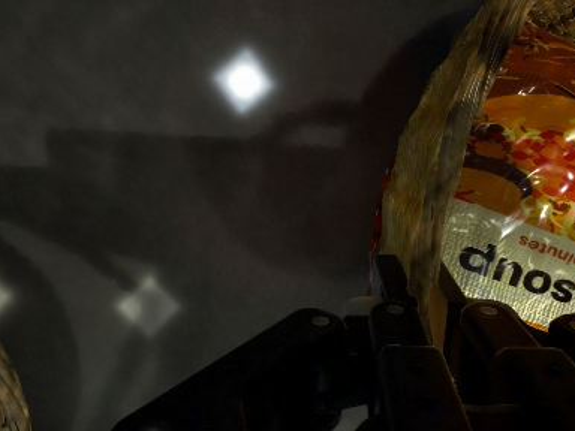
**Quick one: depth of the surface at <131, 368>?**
About 22.2 centimeters

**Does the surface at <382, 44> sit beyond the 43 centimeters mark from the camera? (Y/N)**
N

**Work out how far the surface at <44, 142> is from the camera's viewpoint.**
About 18.2 centimeters

